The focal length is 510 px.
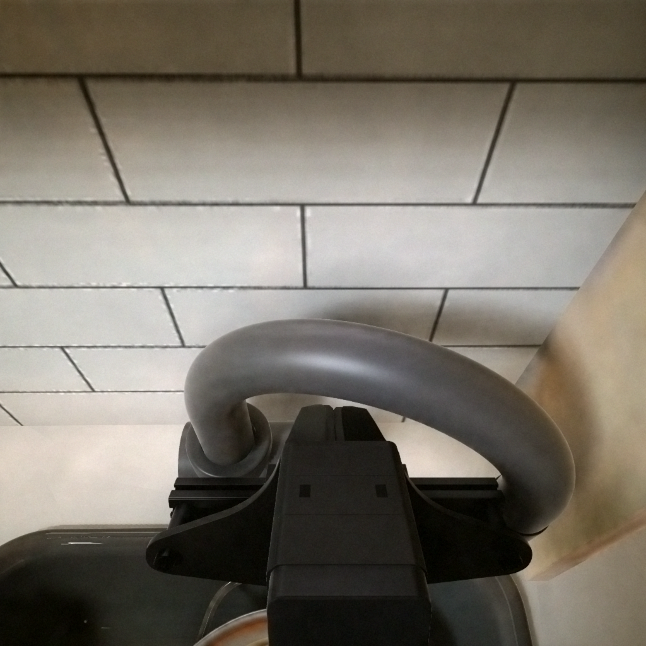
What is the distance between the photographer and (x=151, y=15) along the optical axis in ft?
0.346

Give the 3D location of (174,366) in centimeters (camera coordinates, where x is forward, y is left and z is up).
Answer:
(21.9, 6.3, -1.9)

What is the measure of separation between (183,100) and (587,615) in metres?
0.244

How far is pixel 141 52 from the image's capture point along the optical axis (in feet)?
0.366

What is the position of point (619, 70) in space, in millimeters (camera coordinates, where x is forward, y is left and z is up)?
(115, -66, 56)

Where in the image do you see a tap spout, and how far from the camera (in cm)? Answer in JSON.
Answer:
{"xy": [538, 453], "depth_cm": 12.8}

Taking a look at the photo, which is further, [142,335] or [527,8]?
[142,335]

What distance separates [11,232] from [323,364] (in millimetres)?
106

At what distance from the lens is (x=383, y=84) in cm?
11.8

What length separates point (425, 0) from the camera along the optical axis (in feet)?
0.339

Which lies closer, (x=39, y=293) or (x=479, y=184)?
(x=479, y=184)

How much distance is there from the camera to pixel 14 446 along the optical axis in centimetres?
25.8

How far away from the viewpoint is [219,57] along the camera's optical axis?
112mm

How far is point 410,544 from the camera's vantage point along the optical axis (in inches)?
3.69

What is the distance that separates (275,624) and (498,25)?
123 millimetres

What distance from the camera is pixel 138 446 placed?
0.258m

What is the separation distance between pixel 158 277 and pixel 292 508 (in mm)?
100

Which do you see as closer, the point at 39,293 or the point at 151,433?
the point at 39,293
